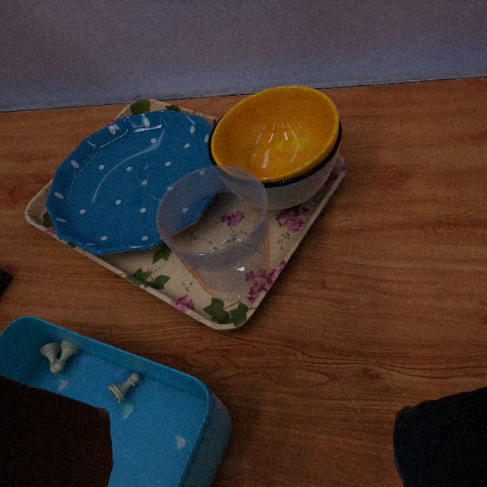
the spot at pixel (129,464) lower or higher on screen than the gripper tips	lower
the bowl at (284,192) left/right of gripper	right
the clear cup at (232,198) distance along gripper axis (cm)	28.4
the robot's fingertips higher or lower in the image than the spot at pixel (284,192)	lower
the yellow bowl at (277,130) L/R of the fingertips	right
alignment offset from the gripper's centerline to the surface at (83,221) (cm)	left: 14.9 and down: 4.4
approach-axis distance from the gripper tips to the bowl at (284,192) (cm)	28.0
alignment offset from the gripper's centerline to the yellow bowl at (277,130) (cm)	right: 4.9 and up: 4.7
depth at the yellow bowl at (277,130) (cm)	42.7
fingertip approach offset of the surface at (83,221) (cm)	36.9
